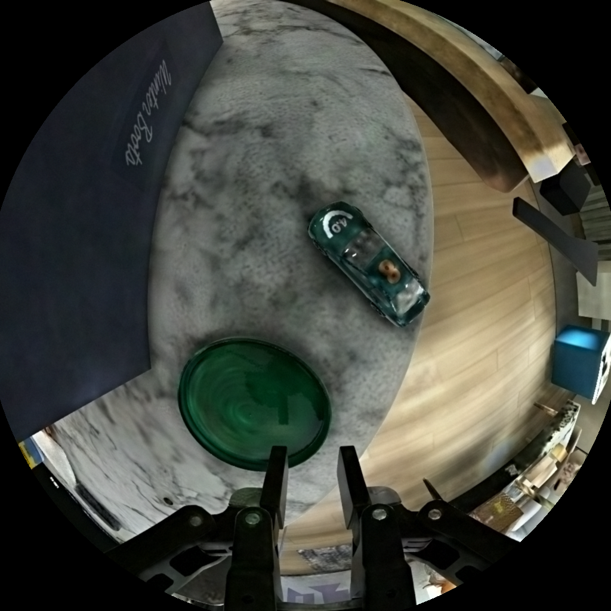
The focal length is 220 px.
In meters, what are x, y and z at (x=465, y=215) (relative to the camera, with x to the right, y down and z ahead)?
(0.792, -0.449, 0.828)

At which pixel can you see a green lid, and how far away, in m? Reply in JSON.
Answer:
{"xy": [219, 412], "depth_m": 0.111}

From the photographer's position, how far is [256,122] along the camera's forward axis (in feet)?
0.338

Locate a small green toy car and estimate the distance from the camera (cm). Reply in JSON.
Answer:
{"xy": [330, 234], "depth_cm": 9.6}

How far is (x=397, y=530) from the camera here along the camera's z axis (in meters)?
0.037

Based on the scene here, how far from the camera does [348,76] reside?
99 millimetres

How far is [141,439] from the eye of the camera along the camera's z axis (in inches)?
4.68

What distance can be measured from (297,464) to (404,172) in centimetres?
18.8

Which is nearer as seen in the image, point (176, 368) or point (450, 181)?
point (176, 368)

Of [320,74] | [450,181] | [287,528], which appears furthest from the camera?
[287,528]

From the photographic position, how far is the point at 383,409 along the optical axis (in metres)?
0.116

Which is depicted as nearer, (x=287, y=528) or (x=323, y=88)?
(x=323, y=88)

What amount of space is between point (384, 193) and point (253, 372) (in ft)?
0.396

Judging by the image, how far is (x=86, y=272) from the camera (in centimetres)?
5.9

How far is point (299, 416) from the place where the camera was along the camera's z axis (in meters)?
0.112

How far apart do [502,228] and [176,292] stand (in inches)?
56.67

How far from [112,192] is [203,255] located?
0.202ft

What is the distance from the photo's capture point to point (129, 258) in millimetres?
88

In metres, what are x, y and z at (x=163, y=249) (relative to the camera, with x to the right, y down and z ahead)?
(-0.084, -0.033, 0.109)
